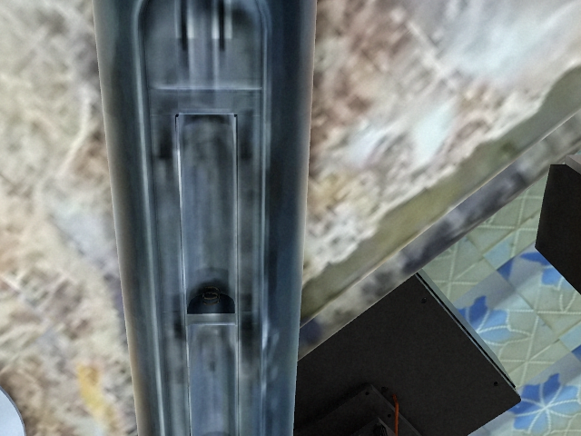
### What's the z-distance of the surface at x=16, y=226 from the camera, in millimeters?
146 millimeters

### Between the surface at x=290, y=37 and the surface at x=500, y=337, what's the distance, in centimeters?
143.4 centimeters

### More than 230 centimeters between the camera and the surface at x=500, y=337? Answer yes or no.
No

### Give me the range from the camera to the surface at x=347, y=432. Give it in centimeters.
101.3 centimeters

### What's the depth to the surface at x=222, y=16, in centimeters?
11.9 centimeters

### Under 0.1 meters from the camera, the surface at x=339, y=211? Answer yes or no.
No

